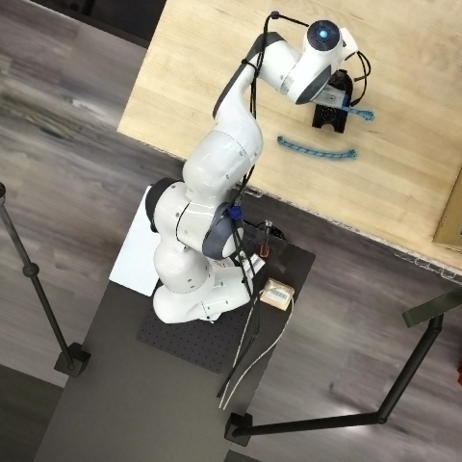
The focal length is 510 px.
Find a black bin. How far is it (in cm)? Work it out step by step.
Pixel: (319, 119)
Endpoints: (313, 115), (345, 122)
Span in the image = sqrt((345 - 313)^2 + (122 - 115)^2) = 33 px
Real span: about 10.0 cm
Depth = focal length * real span / span in the image = 510 * 10.0 / 33 = 154.5 cm
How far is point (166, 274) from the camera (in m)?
1.04
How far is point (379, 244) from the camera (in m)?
2.45
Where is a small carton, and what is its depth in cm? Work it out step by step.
Pixel: (272, 298)
Endpoints: (263, 291), (289, 302)
Span in the image = sqrt((289 - 263)^2 + (302 - 291)^2) = 28 px
Real span: about 9.1 cm
Depth = focal length * real span / span in the image = 510 * 9.1 / 28 = 165.8 cm
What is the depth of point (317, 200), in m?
1.57
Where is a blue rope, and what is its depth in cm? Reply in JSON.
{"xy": [282, 141], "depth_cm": 153.3}
